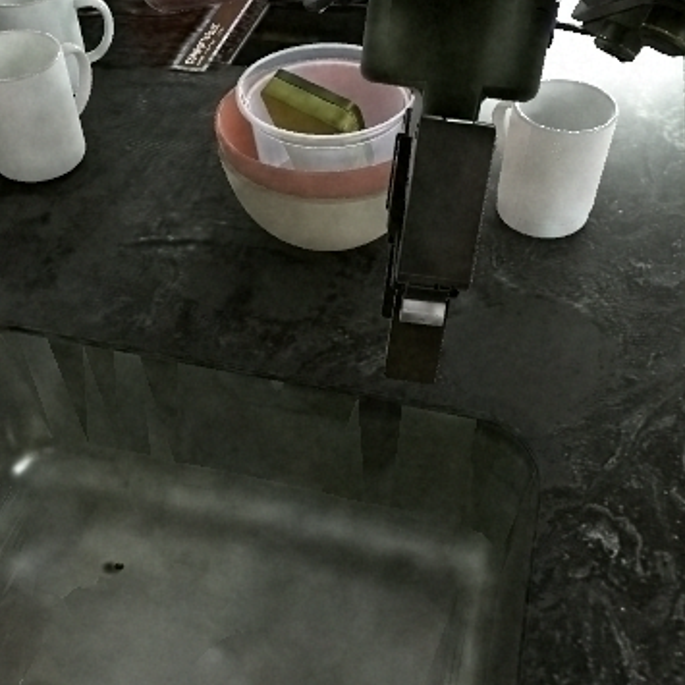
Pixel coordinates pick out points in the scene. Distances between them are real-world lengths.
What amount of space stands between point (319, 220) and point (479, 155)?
24.5cm

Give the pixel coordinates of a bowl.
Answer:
(238, 137)

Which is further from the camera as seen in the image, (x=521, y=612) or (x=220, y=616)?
(x=220, y=616)

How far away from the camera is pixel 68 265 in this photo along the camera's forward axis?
1.898 feet

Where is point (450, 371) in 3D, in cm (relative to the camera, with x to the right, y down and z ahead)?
(6.8, 1.8, 50.8)

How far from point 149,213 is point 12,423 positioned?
18.9 centimetres

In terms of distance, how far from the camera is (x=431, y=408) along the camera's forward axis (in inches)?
19.39

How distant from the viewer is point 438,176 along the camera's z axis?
0.937 feet

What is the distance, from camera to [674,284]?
1.845ft

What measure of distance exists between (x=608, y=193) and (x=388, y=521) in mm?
302

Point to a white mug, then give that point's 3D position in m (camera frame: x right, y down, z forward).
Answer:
(18, 103), at (-0.236, -0.173, 0.592)

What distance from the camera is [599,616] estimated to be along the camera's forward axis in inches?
15.61

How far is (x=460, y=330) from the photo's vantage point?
0.53 m

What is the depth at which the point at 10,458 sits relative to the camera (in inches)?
24.04

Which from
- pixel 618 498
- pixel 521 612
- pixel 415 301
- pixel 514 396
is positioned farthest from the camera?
pixel 514 396

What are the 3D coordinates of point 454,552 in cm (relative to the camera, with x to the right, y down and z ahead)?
(8.0, 15.1, 57.4)

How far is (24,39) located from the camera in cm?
63.4

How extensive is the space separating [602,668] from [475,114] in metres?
0.26

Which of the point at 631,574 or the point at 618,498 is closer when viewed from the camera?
the point at 631,574
